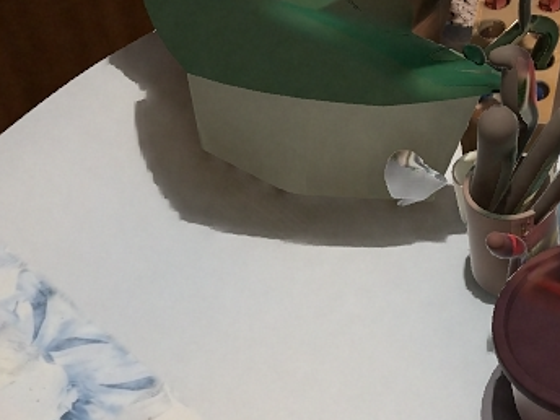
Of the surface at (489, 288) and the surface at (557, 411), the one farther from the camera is the surface at (489, 288).
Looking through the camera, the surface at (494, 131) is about 1.11 m away.
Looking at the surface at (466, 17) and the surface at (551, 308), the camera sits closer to the surface at (551, 308).
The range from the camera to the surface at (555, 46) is 1.24 m.
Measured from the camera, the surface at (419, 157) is 1.21 m away.
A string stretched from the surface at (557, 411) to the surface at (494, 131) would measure 0.20 m.
